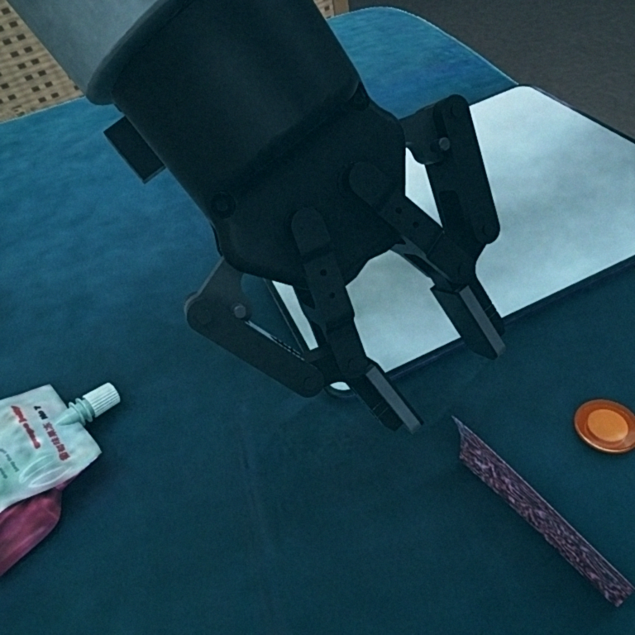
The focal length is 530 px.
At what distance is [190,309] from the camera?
185 mm

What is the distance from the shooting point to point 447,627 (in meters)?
0.23

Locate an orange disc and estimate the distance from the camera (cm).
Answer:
[609,417], 26.6 cm

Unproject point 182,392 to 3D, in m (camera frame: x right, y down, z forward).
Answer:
(-0.086, 0.047, 0.335)

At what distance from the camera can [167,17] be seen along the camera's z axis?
0.498ft

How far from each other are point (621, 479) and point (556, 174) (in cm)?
24.0

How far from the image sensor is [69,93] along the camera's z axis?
90.2 cm

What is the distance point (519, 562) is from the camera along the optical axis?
0.24m

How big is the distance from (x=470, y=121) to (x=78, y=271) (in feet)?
1.15

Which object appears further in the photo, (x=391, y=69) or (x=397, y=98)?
(x=391, y=69)

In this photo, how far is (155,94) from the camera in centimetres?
15.9

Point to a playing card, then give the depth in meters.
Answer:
[583,551], 0.214 meters

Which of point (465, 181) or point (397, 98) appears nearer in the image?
point (465, 181)

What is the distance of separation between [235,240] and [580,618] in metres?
0.21

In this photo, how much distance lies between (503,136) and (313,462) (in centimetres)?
32.3

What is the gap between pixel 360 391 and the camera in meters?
0.21

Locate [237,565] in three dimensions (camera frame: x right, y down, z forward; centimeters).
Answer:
(-3.9, 12.1, 25.8)

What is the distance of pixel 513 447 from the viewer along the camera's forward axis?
273 millimetres

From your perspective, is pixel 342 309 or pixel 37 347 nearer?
pixel 342 309
